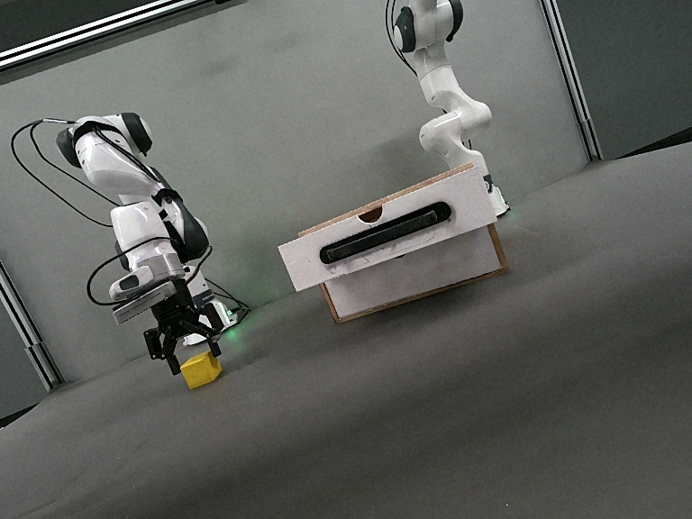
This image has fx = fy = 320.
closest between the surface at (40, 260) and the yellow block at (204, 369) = the yellow block at (204, 369)
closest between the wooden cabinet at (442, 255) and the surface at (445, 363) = the surface at (445, 363)
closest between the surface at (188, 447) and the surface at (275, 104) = the surface at (188, 447)
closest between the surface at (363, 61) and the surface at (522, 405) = the surface at (522, 405)
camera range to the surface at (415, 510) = 0.211 m
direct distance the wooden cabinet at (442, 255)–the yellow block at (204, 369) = 0.502 m
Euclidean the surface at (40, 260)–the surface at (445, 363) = 1.505 m
